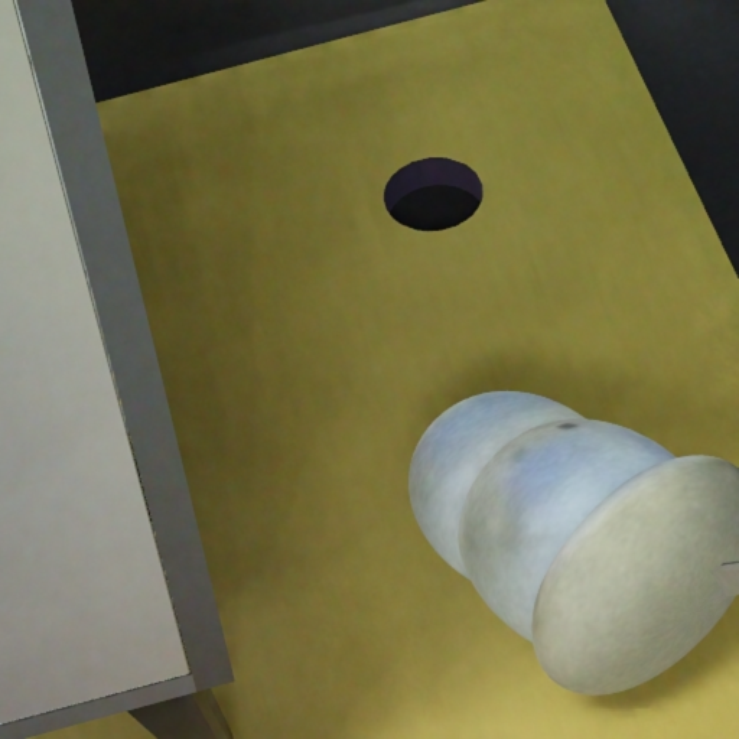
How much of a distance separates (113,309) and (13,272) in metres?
0.048

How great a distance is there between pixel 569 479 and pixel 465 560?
0.248ft

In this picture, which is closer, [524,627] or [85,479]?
[85,479]

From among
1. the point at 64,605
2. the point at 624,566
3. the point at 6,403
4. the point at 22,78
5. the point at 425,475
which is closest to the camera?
the point at 22,78

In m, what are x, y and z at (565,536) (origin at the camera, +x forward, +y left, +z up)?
(1.425, -0.093, -0.079)

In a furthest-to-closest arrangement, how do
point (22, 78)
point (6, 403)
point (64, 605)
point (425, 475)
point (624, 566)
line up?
point (425, 475), point (624, 566), point (64, 605), point (6, 403), point (22, 78)

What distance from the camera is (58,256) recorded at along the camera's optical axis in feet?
3.714

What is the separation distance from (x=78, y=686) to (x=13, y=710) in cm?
3.1

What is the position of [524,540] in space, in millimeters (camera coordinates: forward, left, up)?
(1434, -74, -82)

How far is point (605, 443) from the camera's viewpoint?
4.762 ft

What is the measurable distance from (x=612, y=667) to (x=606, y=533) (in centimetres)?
7.1

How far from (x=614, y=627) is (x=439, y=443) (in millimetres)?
142

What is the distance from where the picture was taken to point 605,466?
4.718 feet

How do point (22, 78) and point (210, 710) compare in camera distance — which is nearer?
point (22, 78)

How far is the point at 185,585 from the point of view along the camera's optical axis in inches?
51.52

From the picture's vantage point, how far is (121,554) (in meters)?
1.280

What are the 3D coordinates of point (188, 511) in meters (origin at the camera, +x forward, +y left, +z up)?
(1.270, 0.077, -0.060)

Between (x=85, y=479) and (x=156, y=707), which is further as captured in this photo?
(x=156, y=707)

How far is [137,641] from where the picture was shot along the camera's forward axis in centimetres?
133.0

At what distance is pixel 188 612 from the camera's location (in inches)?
52.13

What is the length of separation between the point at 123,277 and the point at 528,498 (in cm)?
34.8

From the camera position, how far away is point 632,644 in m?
1.428

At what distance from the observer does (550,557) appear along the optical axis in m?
1.427
